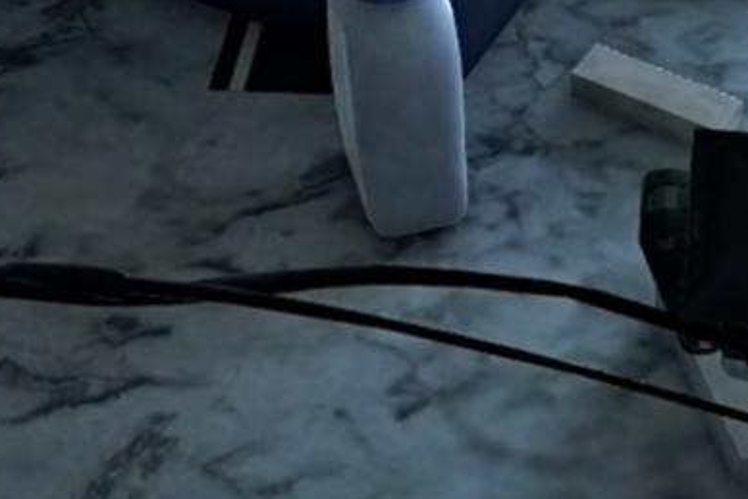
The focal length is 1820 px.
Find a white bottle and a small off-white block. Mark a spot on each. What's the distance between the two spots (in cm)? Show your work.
White bottle: pixel (409, 174), depth ≈ 73.9 cm
Small off-white block: pixel (635, 89), depth ≈ 81.4 cm
Offset in the image plane ≈ 10.3 cm
Depth offset = 81.4 - 73.9 = 7.5 cm
Total distance = √(offset in the image plane² + depth offset²) = √(10.3² + 7.5²) = 12.7 cm
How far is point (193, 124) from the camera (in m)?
0.82
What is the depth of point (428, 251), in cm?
76.6
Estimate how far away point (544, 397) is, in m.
0.71
